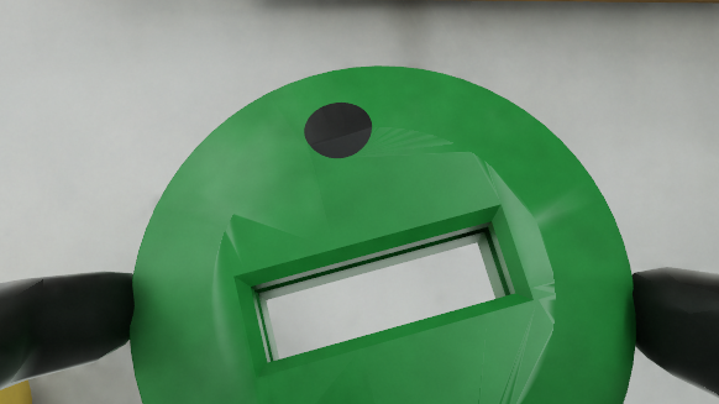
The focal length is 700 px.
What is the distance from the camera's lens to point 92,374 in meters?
0.184

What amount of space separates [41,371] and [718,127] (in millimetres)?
189

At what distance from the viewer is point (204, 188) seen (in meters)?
0.092

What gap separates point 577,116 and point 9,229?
0.163m

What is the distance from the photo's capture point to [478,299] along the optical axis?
18.8 cm

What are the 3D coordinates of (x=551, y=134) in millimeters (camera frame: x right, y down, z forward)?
(27, -9, 96)

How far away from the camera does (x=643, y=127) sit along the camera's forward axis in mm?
200

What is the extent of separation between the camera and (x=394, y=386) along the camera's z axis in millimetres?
82

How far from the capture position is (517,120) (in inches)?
3.76

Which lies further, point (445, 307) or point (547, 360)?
point (445, 307)

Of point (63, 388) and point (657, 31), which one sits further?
point (657, 31)

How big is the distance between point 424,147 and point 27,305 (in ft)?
0.163

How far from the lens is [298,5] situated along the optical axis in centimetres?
21.1

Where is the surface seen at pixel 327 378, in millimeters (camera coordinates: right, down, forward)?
(-4, 21, 83)

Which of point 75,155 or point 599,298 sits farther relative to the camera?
point 75,155

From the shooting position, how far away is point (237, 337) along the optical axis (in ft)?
0.276

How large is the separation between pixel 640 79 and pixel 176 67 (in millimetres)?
138
